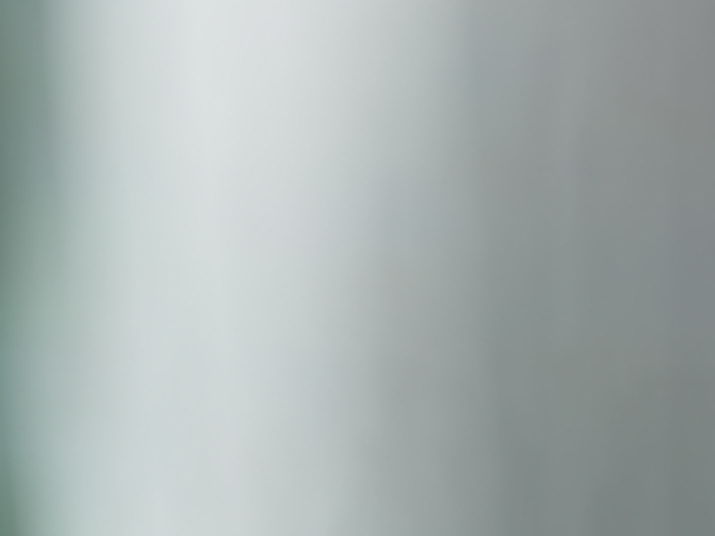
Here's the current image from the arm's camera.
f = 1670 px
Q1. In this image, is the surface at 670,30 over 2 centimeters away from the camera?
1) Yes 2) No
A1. 1

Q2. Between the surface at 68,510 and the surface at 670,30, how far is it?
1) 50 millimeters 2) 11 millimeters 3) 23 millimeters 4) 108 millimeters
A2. 3

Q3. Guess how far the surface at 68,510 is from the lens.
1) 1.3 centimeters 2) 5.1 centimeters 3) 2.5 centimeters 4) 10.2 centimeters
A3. 2

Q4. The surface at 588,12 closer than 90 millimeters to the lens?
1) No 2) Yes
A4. 2

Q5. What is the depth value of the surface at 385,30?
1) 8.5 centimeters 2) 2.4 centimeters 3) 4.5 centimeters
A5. 3

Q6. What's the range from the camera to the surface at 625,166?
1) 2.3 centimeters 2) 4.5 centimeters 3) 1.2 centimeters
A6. 2

